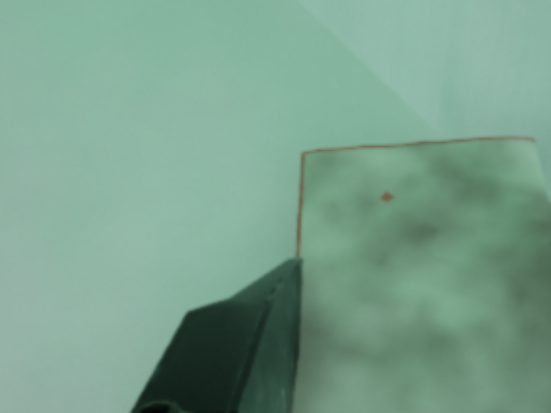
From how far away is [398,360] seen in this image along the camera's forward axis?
0.393ft

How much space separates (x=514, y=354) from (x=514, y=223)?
0.030 m

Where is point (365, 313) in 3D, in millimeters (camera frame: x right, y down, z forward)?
(16, 20, 127)

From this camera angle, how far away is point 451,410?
0.111m

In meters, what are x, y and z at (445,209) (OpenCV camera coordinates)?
(0.035, 0.001, 0.139)

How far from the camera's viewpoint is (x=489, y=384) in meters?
0.113

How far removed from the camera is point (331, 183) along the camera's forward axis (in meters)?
0.149

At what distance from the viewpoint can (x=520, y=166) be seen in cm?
14.4

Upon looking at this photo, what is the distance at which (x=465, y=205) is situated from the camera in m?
0.139

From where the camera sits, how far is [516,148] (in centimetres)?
14.7

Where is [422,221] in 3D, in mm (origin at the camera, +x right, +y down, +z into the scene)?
(29, 3, 138)

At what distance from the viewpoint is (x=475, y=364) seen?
0.116 m

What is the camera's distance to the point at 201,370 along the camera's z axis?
8.9cm

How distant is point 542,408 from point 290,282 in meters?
0.046

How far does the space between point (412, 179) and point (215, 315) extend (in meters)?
0.060
